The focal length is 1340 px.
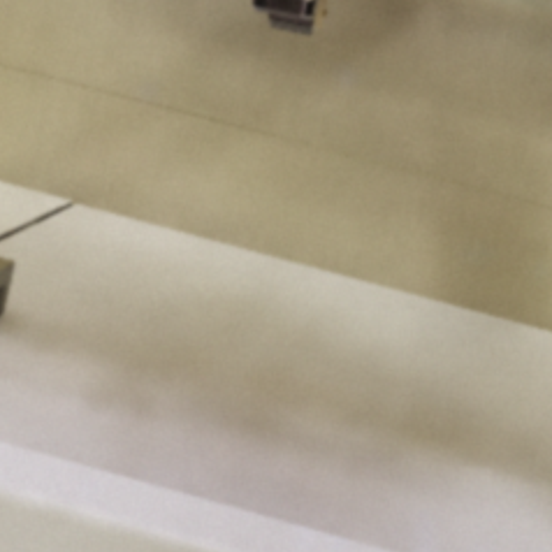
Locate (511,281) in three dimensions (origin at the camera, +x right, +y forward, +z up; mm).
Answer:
(216, 1237, -5)

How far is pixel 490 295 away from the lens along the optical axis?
124.0cm

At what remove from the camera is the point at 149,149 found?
1.240 meters

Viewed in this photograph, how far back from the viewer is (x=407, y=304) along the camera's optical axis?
1103mm

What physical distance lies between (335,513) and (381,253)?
695 millimetres

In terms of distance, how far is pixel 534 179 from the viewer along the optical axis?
122.1 centimetres

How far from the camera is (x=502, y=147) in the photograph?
1.218m

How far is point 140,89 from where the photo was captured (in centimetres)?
123.2

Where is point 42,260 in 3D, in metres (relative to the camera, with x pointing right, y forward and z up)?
(-0.156, 0.900, 0.010)

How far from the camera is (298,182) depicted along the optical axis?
123.5 cm

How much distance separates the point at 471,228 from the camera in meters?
1.231

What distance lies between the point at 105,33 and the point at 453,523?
2.475 feet

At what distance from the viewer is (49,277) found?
0.857 metres

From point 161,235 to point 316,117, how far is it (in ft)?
0.659

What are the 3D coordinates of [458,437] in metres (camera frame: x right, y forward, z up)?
(0.099, 0.733, -0.088)
